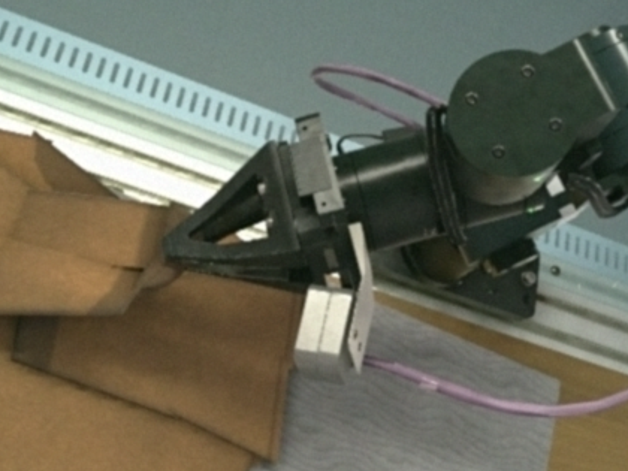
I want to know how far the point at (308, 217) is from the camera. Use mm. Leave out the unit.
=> 433
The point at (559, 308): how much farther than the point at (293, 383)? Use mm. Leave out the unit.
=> 213
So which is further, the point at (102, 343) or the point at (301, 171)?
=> point at (102, 343)
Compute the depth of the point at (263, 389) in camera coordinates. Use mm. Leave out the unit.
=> 538
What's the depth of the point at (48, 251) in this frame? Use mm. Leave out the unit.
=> 496
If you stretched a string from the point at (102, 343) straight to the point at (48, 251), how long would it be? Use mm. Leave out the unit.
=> 63
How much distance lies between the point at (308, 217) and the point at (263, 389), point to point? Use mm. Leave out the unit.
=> 152
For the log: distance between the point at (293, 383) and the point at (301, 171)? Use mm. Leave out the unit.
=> 179
